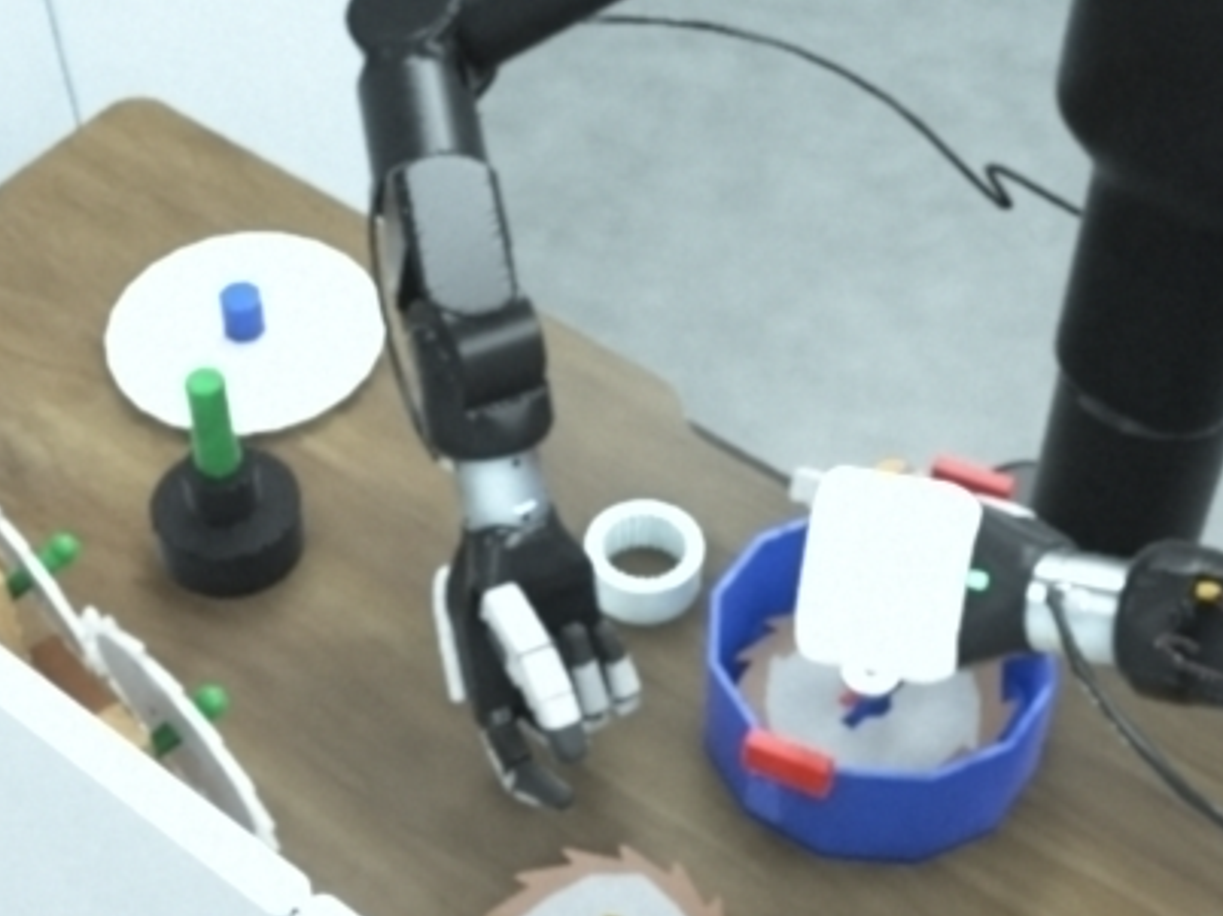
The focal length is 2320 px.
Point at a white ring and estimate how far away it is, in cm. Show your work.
Location: (661, 601)
Edges: (644, 502), (644, 623)
Apparent span = 623 - 502 = 121 px
Physical span ~ 7.5 cm
Depth = focal length * physical span / apparent span = 2320 * 7.5 / 121 = 143.8 cm
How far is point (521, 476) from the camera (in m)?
1.221
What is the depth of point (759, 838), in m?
1.277
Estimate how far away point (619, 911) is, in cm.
115.8
